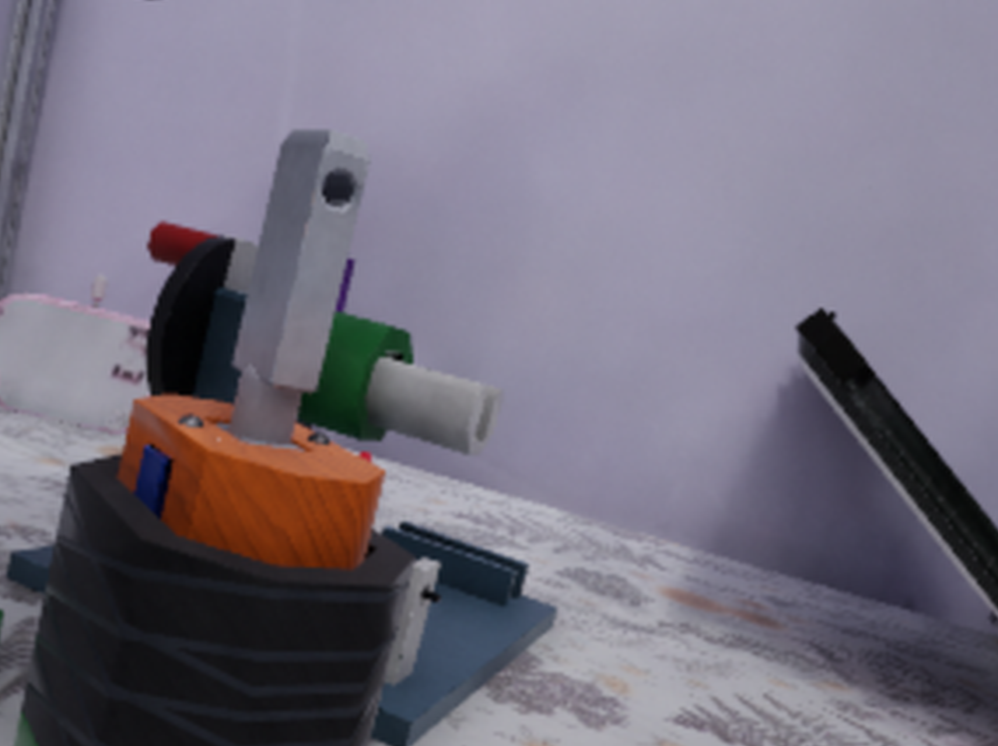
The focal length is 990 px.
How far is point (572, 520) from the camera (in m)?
0.776
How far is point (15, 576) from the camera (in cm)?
36.7
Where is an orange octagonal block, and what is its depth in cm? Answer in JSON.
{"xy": [274, 495], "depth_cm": 20.3}
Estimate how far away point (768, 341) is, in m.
0.789
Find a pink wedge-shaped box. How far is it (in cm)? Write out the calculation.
Location: (96, 365)
Opposite edges: (70, 301), (70, 423)
Apparent size = 423 - 301 = 122 px
Physical size ≈ 8.1 cm
Distance = focal length * physical size / apparent size = 990 * 8.1 / 122 = 65.7 cm
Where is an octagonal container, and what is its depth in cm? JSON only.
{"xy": [166, 719], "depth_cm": 20.0}
